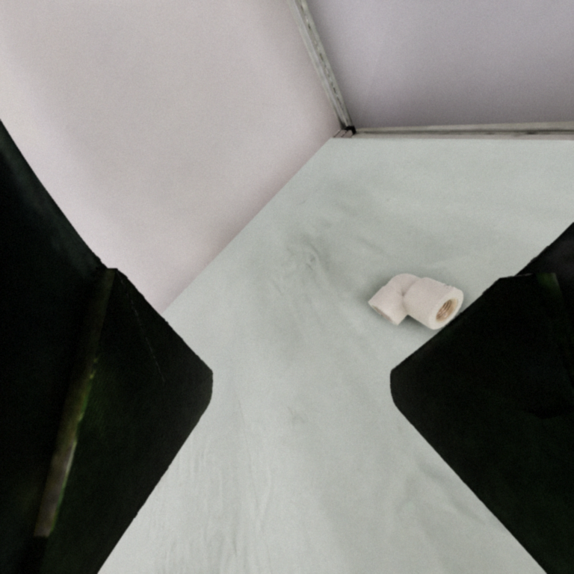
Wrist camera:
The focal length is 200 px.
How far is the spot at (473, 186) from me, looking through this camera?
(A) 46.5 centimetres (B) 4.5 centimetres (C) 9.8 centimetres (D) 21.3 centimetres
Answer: D
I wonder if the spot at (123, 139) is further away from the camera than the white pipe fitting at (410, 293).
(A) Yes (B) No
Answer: A
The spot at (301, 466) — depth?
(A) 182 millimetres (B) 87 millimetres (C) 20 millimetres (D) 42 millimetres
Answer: A
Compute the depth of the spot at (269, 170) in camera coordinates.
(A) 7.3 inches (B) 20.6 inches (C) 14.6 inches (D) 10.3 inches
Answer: B
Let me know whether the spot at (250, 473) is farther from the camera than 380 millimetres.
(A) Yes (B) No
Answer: B
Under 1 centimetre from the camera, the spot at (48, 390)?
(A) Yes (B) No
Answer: B
